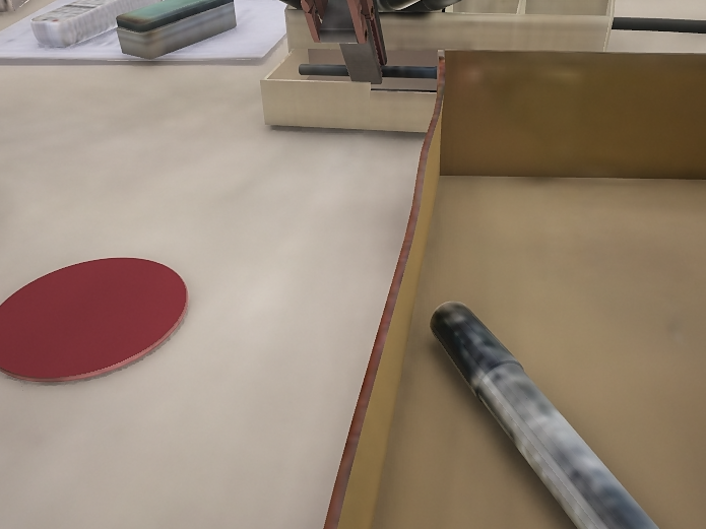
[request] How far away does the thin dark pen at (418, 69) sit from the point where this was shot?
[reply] Roughly 50.9 centimetres.
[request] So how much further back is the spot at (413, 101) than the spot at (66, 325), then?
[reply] Roughly 13.6 centimetres.
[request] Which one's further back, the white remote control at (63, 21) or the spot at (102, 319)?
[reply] The white remote control at (63, 21).
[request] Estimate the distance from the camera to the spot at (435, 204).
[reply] Roughly 41.7 centimetres.
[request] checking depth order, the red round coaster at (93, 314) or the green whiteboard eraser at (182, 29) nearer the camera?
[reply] The red round coaster.
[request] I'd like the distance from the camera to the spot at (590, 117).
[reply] Roughly 41.6 centimetres.
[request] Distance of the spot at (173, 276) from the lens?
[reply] Roughly 37.8 centimetres.
